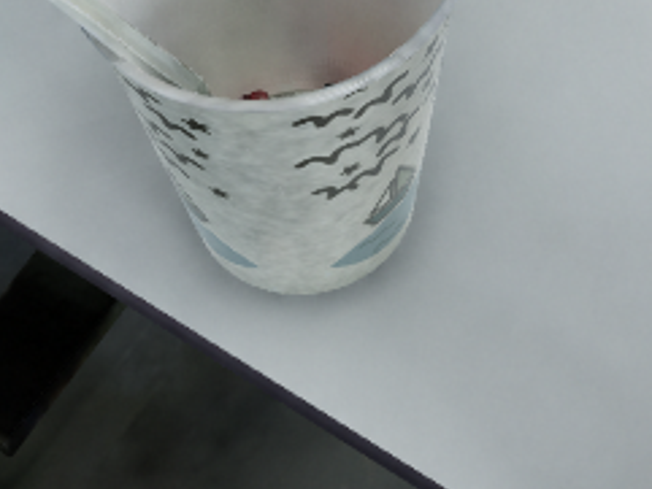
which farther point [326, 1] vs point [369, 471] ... point [369, 471]
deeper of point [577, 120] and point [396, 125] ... point [577, 120]
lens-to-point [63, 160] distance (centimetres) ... 48.0
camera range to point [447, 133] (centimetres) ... 47.6
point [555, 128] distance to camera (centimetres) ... 47.4
